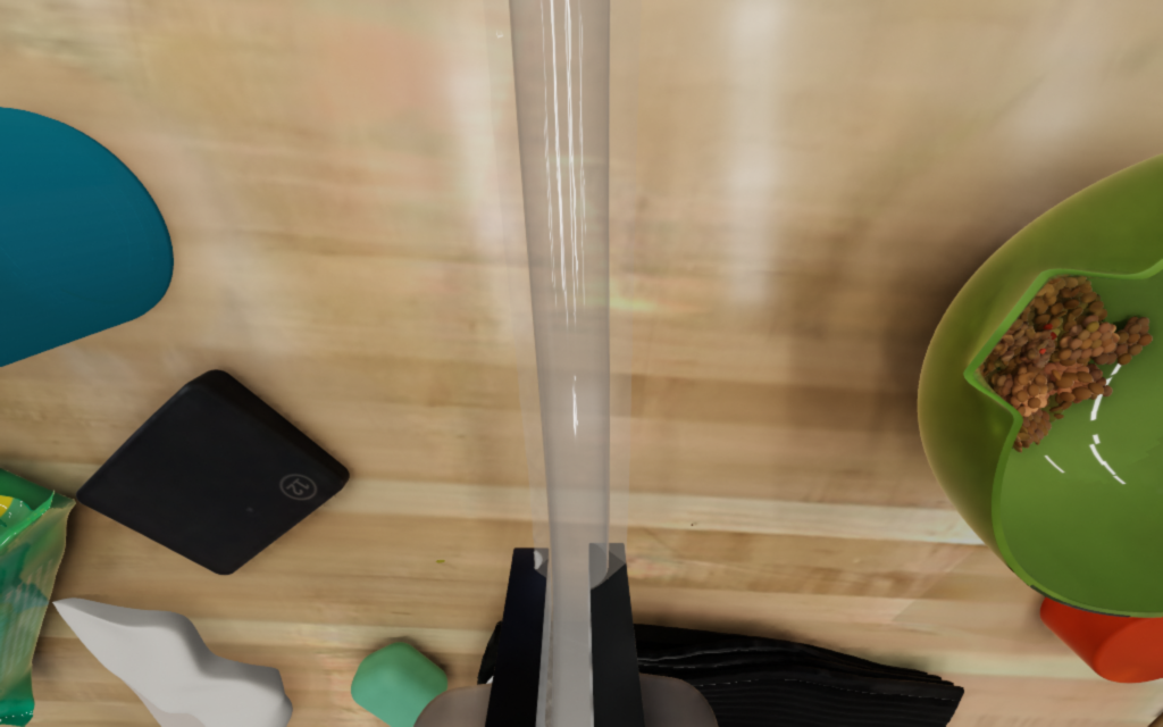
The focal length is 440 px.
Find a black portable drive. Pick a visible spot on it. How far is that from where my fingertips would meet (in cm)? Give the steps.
Where the fingertips would meet: at (571, 577), depth ≈ 10.0 cm
Black portable drive: at (215, 494), depth ≈ 24.4 cm
Forward = object depth − fingertip depth = 24.4 − 10.0 = 14.4 cm
Right of the fingertips ≈ -20.0 cm
Down from the fingertips ≈ 2.4 cm
Total distance = √(forward² + right² + down²) = √(14.4² + (-20.0)² + 2.4²) = 24.8 cm
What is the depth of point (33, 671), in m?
0.336
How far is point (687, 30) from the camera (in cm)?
17.2
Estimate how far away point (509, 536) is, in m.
0.281
